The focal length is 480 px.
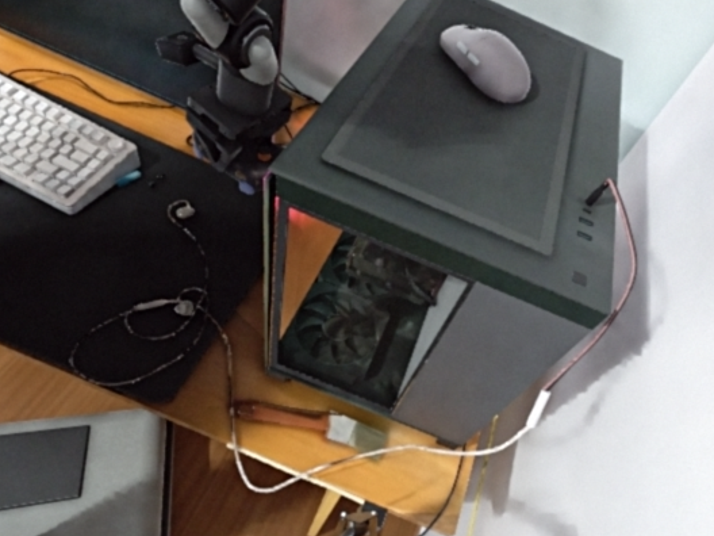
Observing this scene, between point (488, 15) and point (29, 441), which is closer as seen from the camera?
point (488, 15)

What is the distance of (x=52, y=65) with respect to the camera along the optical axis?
96.2cm

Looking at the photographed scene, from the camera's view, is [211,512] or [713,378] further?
[211,512]

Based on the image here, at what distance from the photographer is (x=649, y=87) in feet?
2.607

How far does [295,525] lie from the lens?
48.20 inches

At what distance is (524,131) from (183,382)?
50.8 centimetres

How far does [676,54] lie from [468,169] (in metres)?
0.610

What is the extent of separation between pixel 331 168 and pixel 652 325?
434 mm

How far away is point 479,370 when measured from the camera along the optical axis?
46.9 cm

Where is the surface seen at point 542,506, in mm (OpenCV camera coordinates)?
(262, 331, 622)

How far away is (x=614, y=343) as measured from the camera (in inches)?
24.25

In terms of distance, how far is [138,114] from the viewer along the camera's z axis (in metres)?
0.927

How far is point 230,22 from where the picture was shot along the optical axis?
0.457 meters

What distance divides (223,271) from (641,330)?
0.589 m

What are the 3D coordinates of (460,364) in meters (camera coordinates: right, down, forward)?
(0.110, 0.099, 0.475)

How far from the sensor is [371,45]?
0.505 m

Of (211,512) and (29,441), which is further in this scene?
(211,512)
